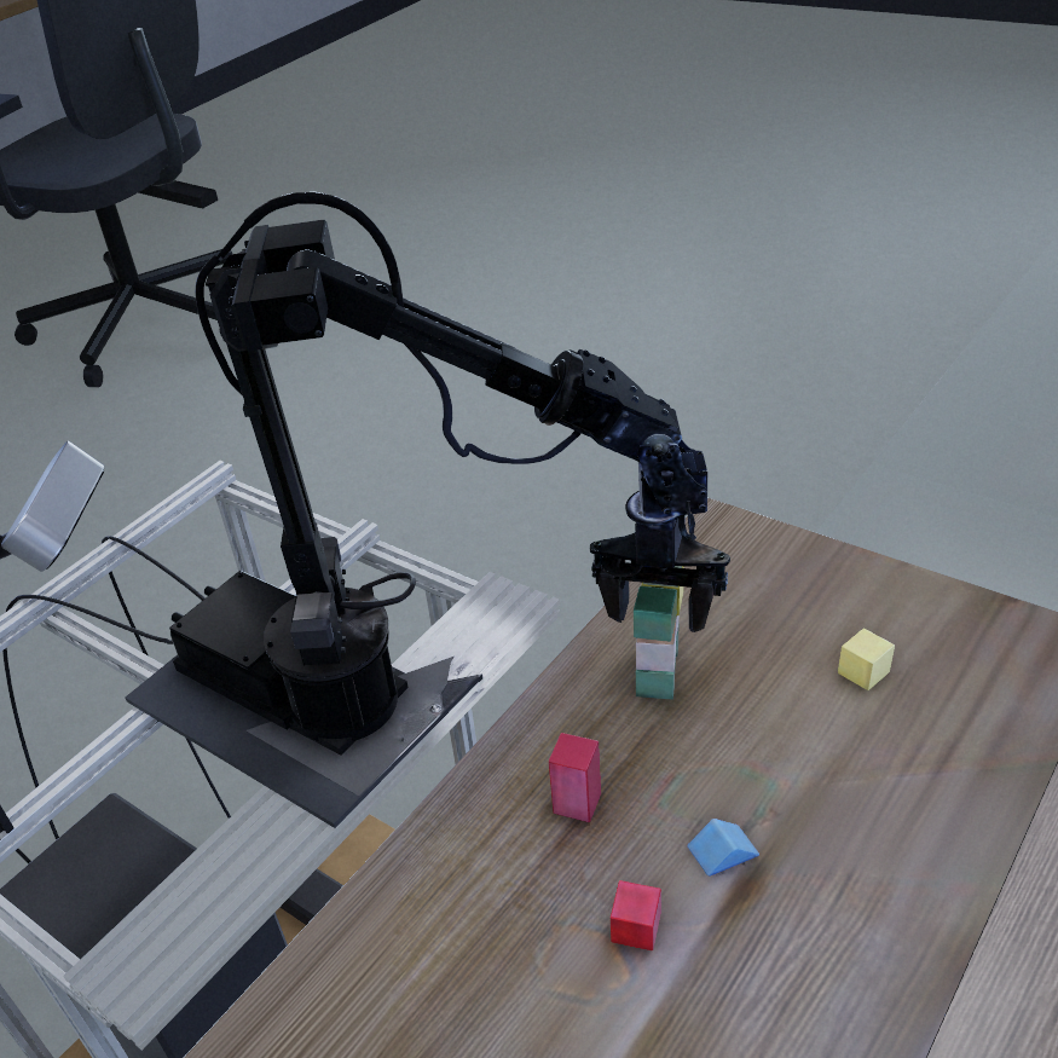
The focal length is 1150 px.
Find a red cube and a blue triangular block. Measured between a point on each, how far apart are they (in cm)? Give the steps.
Red cube: pixel (637, 911), depth ≈ 75.6 cm
Blue triangular block: pixel (717, 836), depth ≈ 80.7 cm
Gap in the image plane ≈ 7.5 cm
Depth gap = 80.7 - 75.6 = 5.1 cm
Straight-line distance = sqrt(gap in the image plane^2 + depth gap^2) = sqrt(7.5^2 + 5.1^2) = 9.1 cm
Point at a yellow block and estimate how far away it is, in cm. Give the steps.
Pixel: (873, 660)
Opposite edges: (852, 681), (878, 636)
Size in the image = sqrt((878 - 852)^2 + (681 - 636)^2) = 52 px
Physical size ≈ 4.1 cm
Depth = focal length * physical size / size in the image = 1150 * 4.1 / 52 = 90.7 cm
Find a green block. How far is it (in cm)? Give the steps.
Pixel: (648, 622)
Opposite edges: (652, 639), (657, 587)
Size in the image = sqrt((657 - 652)^2 + (639 - 587)^2) = 52 px
Physical size ≈ 4.0 cm
Depth = focal length * physical size / size in the image = 1150 * 4.0 / 52 = 88.5 cm
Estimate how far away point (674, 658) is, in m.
0.90
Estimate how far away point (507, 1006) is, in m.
0.75
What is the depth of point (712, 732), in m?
0.90
